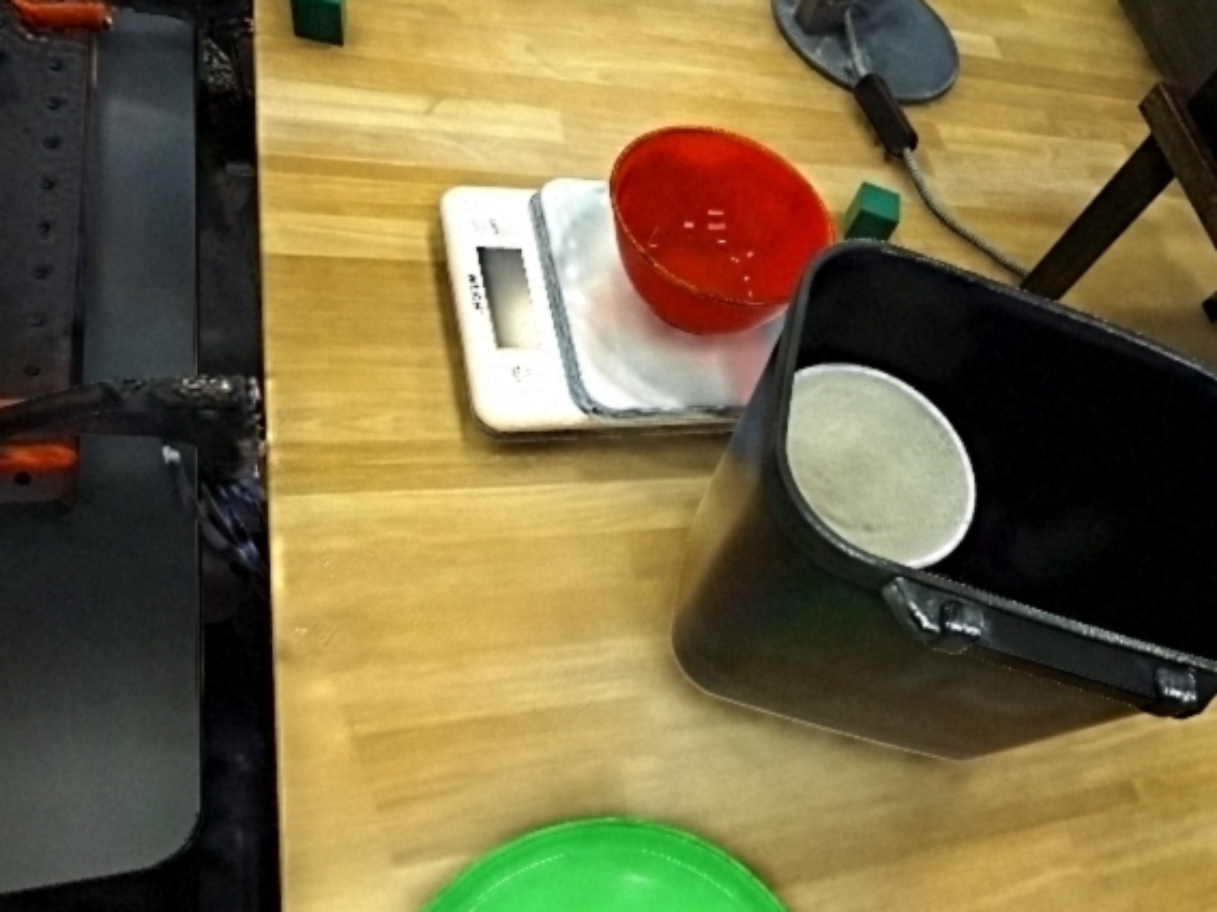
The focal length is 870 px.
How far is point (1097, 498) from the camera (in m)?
0.377
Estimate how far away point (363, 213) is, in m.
0.448
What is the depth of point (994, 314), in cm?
31.2
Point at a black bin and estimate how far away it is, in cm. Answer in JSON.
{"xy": [1175, 591], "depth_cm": 33.7}
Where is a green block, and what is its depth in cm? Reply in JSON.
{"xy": [325, 20], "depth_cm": 47.6}
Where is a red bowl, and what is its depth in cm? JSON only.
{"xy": [745, 245], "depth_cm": 46.4}
